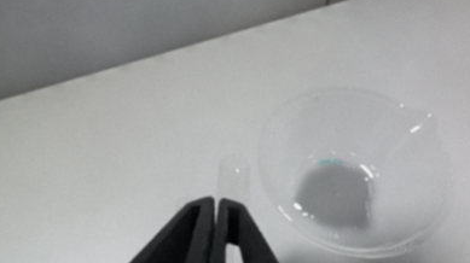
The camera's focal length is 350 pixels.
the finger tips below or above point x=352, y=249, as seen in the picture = above
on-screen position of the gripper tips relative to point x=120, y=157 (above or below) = below
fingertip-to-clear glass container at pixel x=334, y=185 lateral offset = right: 5.9 cm
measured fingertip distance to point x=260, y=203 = 8.6 cm
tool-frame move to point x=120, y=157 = left: 6.5 cm; down: 1.4 cm; forward: 9.9 cm
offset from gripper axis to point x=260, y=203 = right: 1.8 cm; down: 3.3 cm
